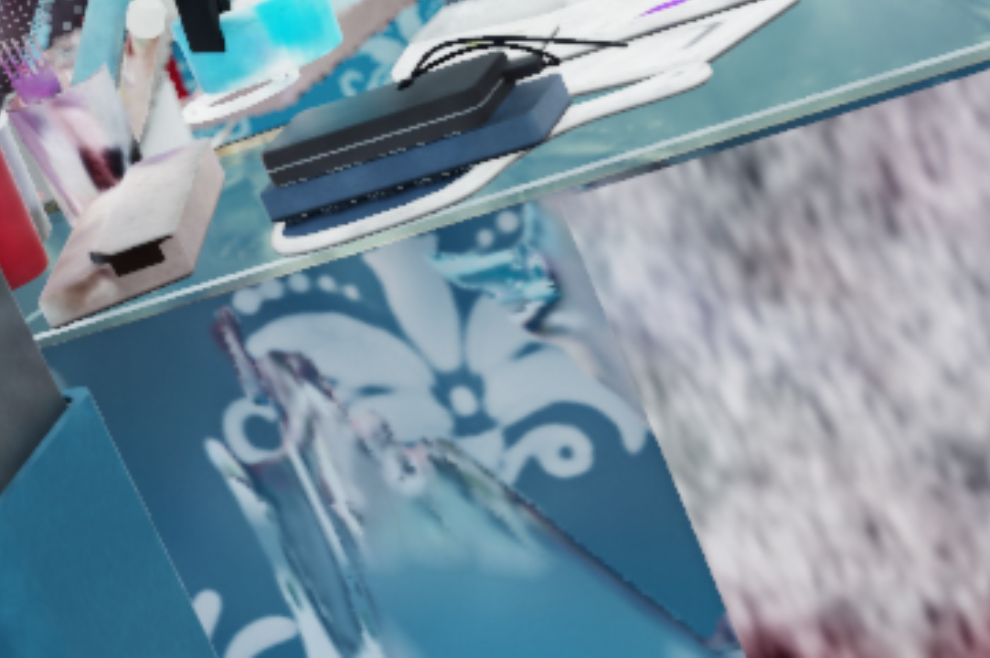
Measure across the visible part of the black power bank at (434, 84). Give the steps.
Physical size ≈ 4.4 cm
Opposite edges: (421, 57), (458, 131)
Apparent size = √((458 − 421)² + (131 − 57)²) = 83 px
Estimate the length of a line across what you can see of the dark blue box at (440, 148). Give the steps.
Physical size ≈ 18.1 cm
Opposite edges: (268, 217), (569, 98)
Apparent size = √((569 − 268)² + (217 − 98)²) = 324 px
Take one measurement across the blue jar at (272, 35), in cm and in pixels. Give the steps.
Physical size ≈ 9.0 cm
Opposite edges: (192, 68), (334, 11)
Apparent size = √((334 − 192)² + (68 − 11)²) = 153 px
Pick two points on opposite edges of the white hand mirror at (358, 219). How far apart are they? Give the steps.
Physical size ≈ 13.0 cm
Opposite edges: (271, 245), (493, 180)
Apparent size = √((493 − 271)² + (245 − 180)²) = 231 px
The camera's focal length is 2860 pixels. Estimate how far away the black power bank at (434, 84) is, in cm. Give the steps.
Distance = focal length × physical size ÷ apparent size = 2860 × 4.4 ÷ 83 = 151.6 cm
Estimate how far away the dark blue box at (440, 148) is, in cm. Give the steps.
Distance = focal length × physical size ÷ apparent size = 2860 × 18.1 ÷ 324 = 159.8 cm
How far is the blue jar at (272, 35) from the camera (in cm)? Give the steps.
Distance = focal length × physical size ÷ apparent size = 2860 × 9.0 ÷ 153 = 168.2 cm
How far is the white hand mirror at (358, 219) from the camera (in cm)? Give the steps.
Distance = focal length × physical size ÷ apparent size = 2860 × 13.0 ÷ 231 = 161.0 cm
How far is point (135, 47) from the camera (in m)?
1.798
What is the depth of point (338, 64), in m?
1.788
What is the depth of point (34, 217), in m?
1.817
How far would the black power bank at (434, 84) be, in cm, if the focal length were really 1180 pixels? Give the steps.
Distance = focal length × physical size ÷ apparent size = 1180 × 4.4 ÷ 83 = 62.6 cm
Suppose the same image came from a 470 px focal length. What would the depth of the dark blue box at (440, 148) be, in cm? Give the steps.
Distance = focal length × physical size ÷ apparent size = 470 × 18.1 ÷ 324 = 26.3 cm
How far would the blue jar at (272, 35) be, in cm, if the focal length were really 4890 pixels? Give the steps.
Distance = focal length × physical size ÷ apparent size = 4890 × 9.0 ÷ 153 = 287.6 cm
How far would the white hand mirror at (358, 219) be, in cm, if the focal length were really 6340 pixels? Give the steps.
Distance = focal length × physical size ÷ apparent size = 6340 × 13.0 ÷ 231 = 356.8 cm
